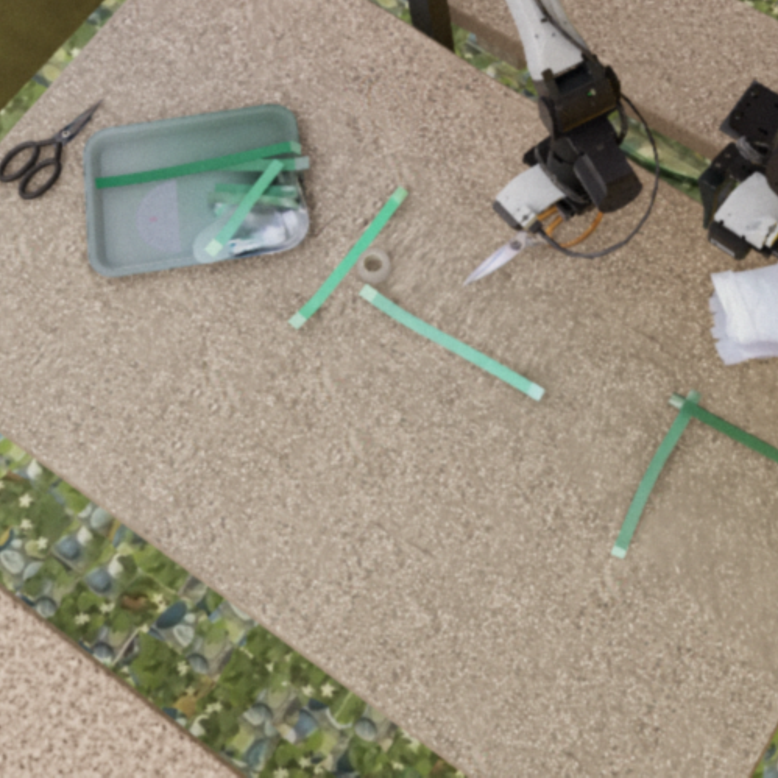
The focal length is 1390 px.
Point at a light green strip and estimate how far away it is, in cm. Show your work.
Pixel: (431, 331)
Opposite edges: (361, 290), (540, 396)
Apparent span = sqrt((540 - 361)**2 + (396 - 290)**2) = 208 px
Physical span ~ 26.3 cm
Depth = focal length * physical span / apparent span = 1390 * 26.3 / 208 = 175.8 cm
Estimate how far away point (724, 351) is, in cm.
173.9
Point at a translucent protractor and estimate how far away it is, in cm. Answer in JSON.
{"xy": [153, 209], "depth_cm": 180.2}
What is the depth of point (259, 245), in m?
1.77
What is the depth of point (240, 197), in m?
1.80
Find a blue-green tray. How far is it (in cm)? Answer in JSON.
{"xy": [114, 226], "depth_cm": 179.7}
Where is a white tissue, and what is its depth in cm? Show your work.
Pixel: (739, 311)
Opposite edges: (747, 271), (762, 358)
Apparent span = sqrt((762 - 747)**2 + (358 - 271)**2) = 88 px
Physical span ~ 11.2 cm
Depth = focal length * physical span / apparent span = 1390 * 11.2 / 88 = 176.9 cm
